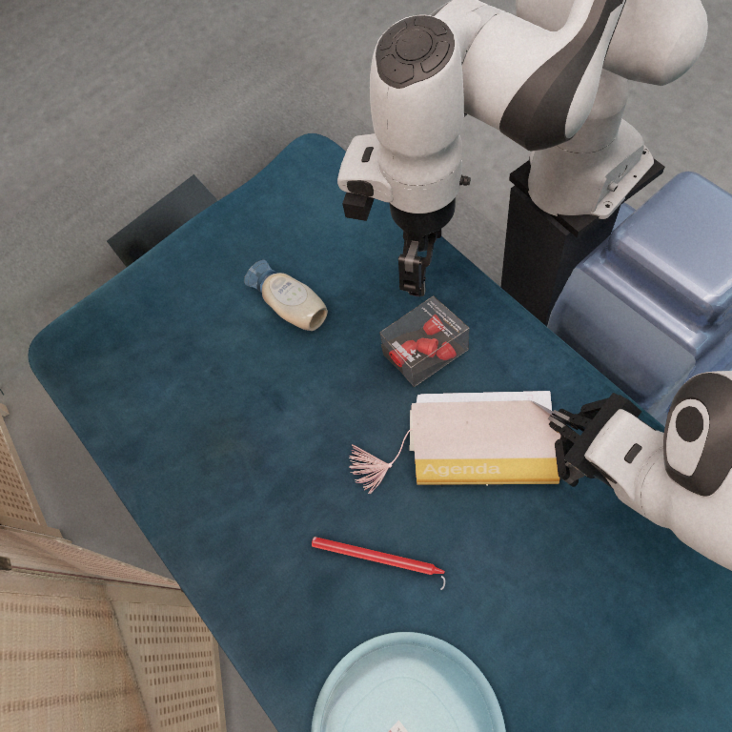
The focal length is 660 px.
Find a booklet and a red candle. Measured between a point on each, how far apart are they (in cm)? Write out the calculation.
Booklet: at (510, 452), depth: about 93.0 cm
Red candle: at (360, 552), depth: about 94.6 cm
Difference in the image plane: about 25.6 cm
Depth difference = 94.6 - 93.0 = 1.6 cm
Distance = sqrt(difference in the image plane^2 + depth difference^2) = sqrt(25.6^2 + 1.6^2) = 25.6 cm
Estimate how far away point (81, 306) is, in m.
1.209
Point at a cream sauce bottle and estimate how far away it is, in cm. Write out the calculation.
Location: (288, 291)
Edge pixels: (251, 266), (322, 323)
Apparent size = sqrt((322 - 251)^2 + (323 - 266)^2) = 91 px
Physical size: about 15.8 cm
Distance = focal length * physical size / apparent size = 660 * 15.8 / 91 = 114.6 cm
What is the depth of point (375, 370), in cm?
107.8
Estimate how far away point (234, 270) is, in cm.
119.7
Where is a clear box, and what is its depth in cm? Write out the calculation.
Location: (428, 350)
Edge pixels: (398, 358), (457, 317)
Apparent size = sqrt((457 - 398)^2 + (358 - 317)^2) = 72 px
Physical size: about 11.1 cm
Distance = focal length * physical size / apparent size = 660 * 11.1 / 72 = 101.8 cm
